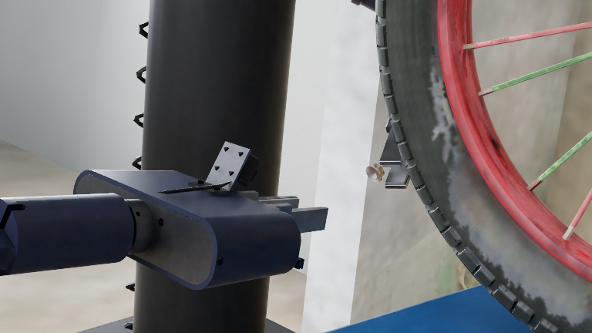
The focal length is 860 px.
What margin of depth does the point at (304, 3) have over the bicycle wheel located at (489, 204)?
199.7 centimetres.
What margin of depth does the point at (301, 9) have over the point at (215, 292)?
159.3 centimetres.
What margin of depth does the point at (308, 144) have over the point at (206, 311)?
163.2 centimetres.
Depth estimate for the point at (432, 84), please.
54.5 centimetres.
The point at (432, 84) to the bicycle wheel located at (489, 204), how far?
8.4 centimetres.
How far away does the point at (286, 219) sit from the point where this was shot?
59.7 centimetres.
